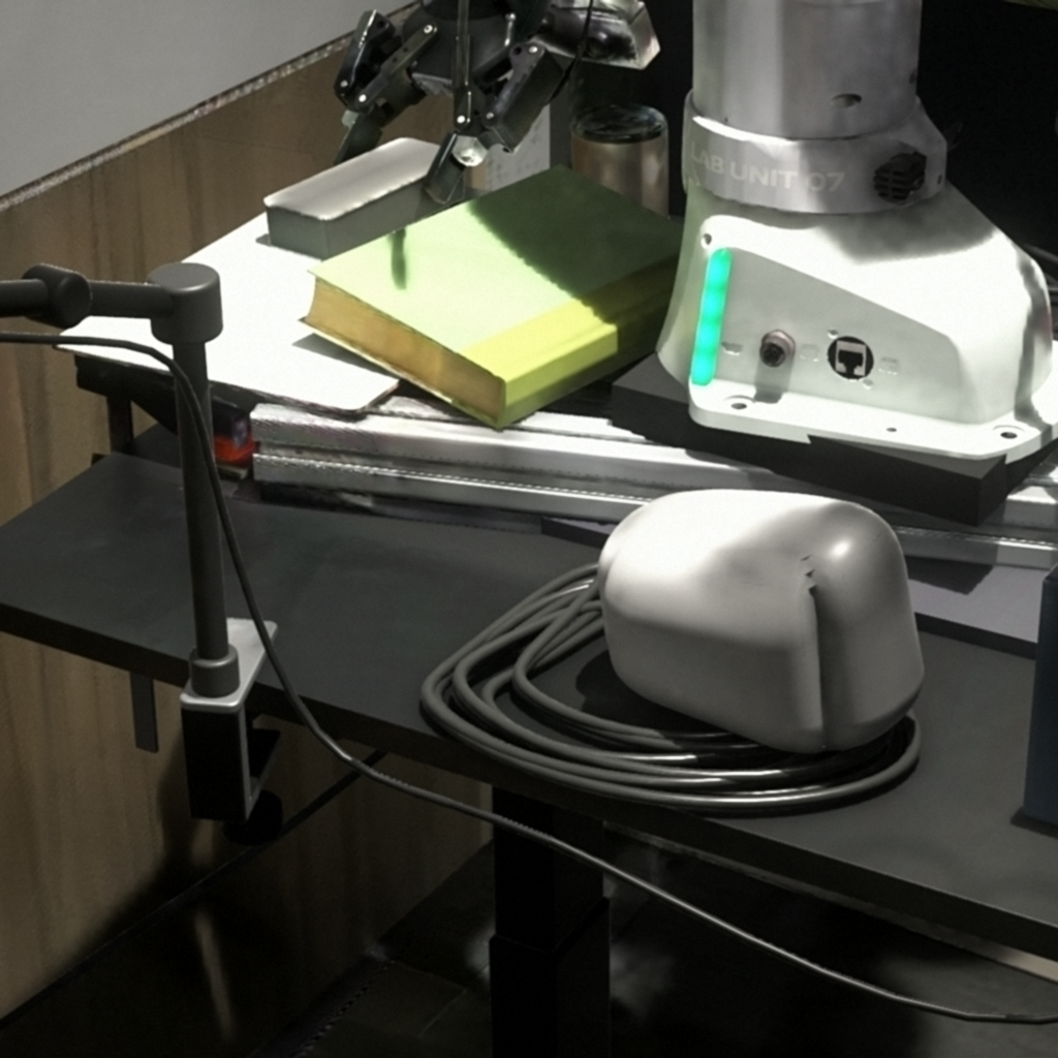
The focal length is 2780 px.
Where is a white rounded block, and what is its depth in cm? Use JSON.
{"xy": [701, 632], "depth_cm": 120.9}
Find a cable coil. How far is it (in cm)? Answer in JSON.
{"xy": [589, 776], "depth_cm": 121.9}
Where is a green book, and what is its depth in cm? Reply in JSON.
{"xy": [515, 252], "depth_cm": 151.7}
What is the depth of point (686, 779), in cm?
121.1
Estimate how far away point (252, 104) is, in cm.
214.0
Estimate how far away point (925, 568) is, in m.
1.374
